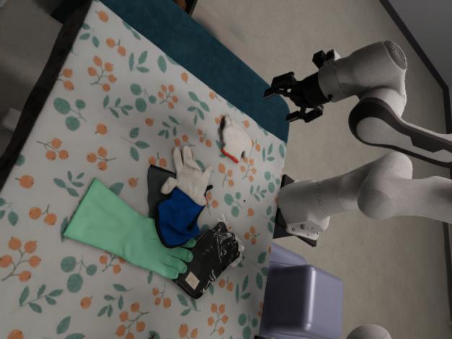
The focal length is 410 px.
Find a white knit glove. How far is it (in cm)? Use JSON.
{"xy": [243, 143], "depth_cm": 120.5}
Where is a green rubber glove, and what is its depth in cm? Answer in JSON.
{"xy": [107, 210], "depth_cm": 85.4}
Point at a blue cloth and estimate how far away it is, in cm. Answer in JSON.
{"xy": [171, 225], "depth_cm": 95.6}
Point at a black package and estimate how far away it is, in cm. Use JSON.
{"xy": [213, 247], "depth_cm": 103.7}
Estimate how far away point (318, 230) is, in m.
1.338
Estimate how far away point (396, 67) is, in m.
0.834
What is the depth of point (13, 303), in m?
0.697
